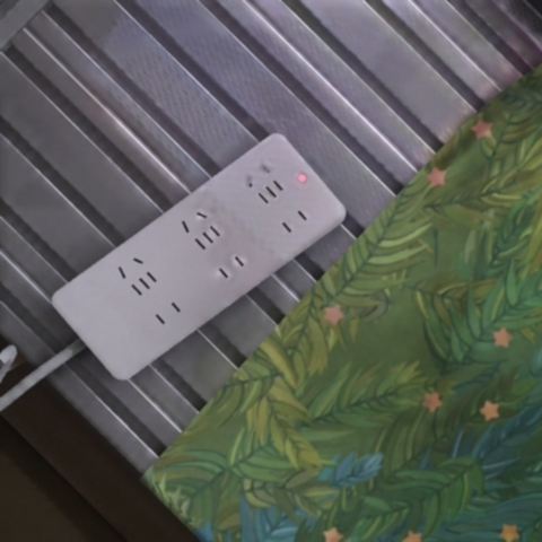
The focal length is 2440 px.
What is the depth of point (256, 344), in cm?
165.6
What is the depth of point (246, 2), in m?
1.67
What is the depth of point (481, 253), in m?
1.66
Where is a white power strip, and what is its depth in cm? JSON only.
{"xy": [252, 206], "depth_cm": 163.1}
